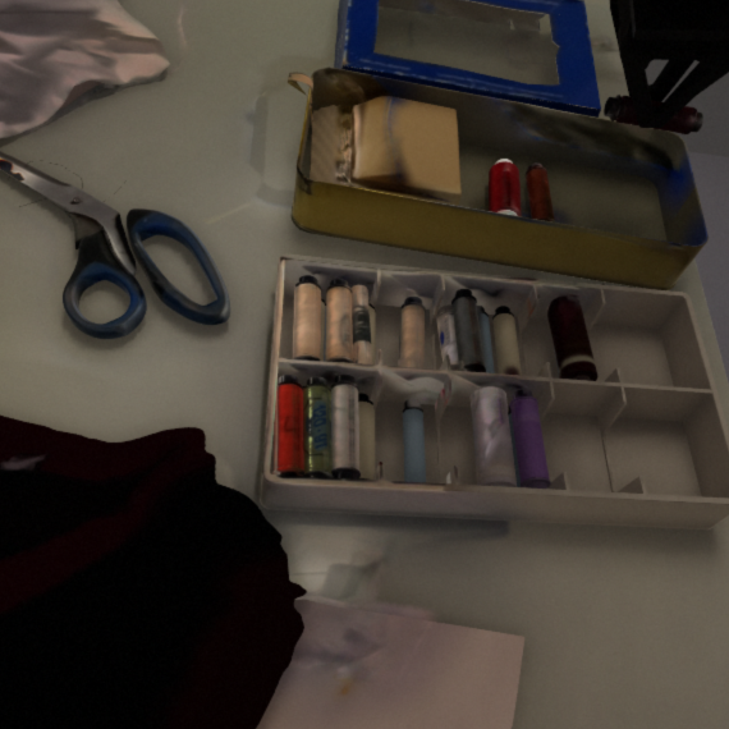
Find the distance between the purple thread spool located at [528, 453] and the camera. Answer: approximately 15.2 inches
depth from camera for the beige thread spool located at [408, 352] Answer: approximately 16.5 inches
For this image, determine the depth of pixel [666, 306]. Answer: approximately 18.0 inches
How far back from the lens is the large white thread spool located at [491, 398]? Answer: approximately 15.6 inches
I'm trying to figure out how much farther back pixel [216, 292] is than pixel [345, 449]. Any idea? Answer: approximately 2.4 inches
